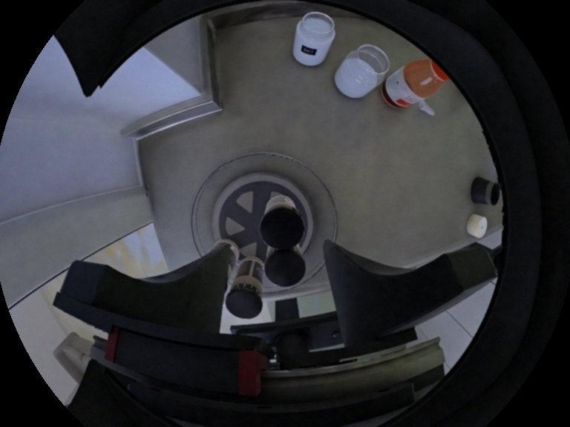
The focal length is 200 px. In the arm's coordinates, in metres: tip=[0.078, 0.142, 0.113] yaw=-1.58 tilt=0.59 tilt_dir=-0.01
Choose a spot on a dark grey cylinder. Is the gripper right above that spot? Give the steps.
Dark grey cylinder: pixel (485, 187)
Spot straight below the gripper: (275, 223)
Offset right in the picture ≈ 0.427 m
Offset up in the picture ≈ 0.031 m
Picture right, in the arm's axes = (cos(yaw), sin(yaw)) = (cos(-1.58), sin(-1.58)) = (-0.009, -1.000)
Picture up, in the arm's axes = (-sin(yaw), cos(yaw)) = (1.000, -0.009)
Move = offset right × picture right + offset up × picture up = 0.427 × (-0.009, -1.000) + 0.031 × (1.000, -0.009) = (0.027, -0.427) m
Target = tip + move = (0.078, 0.142) + (0.027, -0.427) = (0.105, -0.285) m
Distance to move = √(0.027² + (-0.427)²) = 0.428 m
Lined up (within 0.02 m)? 0.428 ≥ 0.02, so no
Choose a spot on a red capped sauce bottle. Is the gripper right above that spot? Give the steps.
Red capped sauce bottle: pixel (396, 93)
Spot straight below the gripper: (275, 223)
Offset right in the picture ≈ 0.180 m
Offset up in the picture ≈ 0.165 m
Picture right, in the arm's axes = (cos(yaw), sin(yaw)) = (cos(-1.58), sin(-1.58)) = (-0.009, -1.000)
Picture up, in the arm's axes = (-sin(yaw), cos(yaw)) = (1.000, -0.009)
Move = offset right × picture right + offset up × picture up = 0.180 × (-0.009, -1.000) + 0.165 × (1.000, -0.009) = (0.163, -0.181) m
Target = tip + move = (0.078, 0.142) + (0.163, -0.181) = (0.241, -0.039) m
Distance to move = √(0.163² + (-0.181)²) = 0.244 m
Lined up (within 0.02 m)? 0.244 ≥ 0.02, so no
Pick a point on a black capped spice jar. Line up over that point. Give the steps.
Black capped spice jar: pixel (255, 274)
Spot straight below the gripper: (275, 223)
Offset right in the picture ≈ -0.029 m
Offset up in the picture ≈ -0.080 m
Picture right, in the arm's axes = (cos(yaw), sin(yaw)) = (cos(-1.58), sin(-1.58)) = (-0.009, -1.000)
Picture up, in the arm's axes = (-sin(yaw), cos(yaw)) = (1.000, -0.009)
Move = offset right × picture right + offset up × picture up = -0.029 × (-0.009, -1.000) + (-0.080) × (1.000, -0.009) = (-0.080, 0.030) m
Target = tip + move = (0.078, 0.142) + (-0.080, 0.030) = (-0.002, 0.172) m
Distance to move = √((-0.080)² + 0.030²) = 0.085 m
Lined up before moving (within 0.02 m)? 0.085 ≥ 0.02, so no
